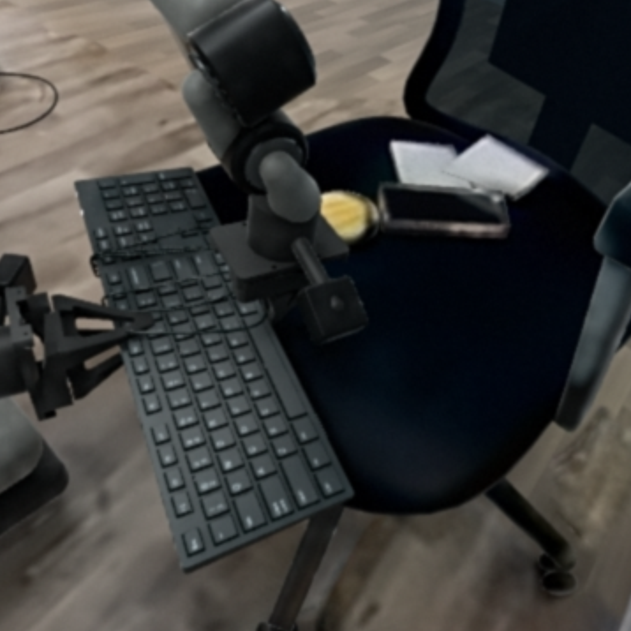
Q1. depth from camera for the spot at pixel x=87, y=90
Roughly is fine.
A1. 67 inches

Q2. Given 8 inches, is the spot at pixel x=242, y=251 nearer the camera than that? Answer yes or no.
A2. No

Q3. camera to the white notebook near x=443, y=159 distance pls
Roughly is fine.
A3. 31 inches

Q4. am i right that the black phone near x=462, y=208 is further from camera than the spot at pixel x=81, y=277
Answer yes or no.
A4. No

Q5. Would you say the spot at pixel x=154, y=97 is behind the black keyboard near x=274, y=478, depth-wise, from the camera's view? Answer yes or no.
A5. Yes

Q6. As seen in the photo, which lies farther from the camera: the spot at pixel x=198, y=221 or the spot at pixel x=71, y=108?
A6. The spot at pixel x=71, y=108

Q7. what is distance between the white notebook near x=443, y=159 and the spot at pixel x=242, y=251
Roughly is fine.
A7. 16 inches

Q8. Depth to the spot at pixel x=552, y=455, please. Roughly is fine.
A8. 40 inches

